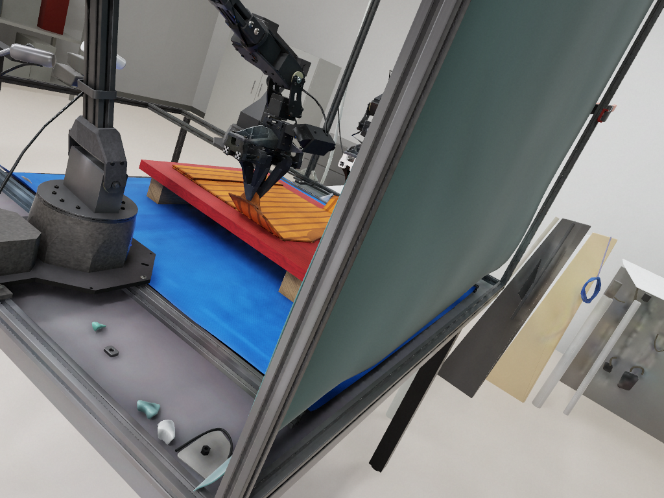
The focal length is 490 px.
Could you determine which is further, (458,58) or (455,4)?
(458,58)

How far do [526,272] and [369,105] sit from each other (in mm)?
1368

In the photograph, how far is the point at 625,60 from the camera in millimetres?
1232

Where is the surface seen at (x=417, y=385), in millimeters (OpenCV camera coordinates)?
(268, 426, 1525)

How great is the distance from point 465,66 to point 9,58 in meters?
2.228

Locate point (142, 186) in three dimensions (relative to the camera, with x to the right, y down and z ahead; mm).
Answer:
(-417, -138, 1079)

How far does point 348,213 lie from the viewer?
0.314 m

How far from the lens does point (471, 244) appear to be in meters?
0.806

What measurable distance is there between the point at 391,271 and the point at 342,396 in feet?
0.767

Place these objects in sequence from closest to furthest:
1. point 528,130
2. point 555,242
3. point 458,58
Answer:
point 458,58 → point 528,130 → point 555,242

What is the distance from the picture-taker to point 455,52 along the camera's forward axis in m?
0.357

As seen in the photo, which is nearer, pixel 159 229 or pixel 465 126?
pixel 465 126

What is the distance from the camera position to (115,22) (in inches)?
21.73

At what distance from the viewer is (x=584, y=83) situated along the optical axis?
3.115 ft

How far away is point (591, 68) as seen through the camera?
36.23 inches

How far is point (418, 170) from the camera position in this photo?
0.422 metres

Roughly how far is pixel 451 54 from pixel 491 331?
207.6 cm
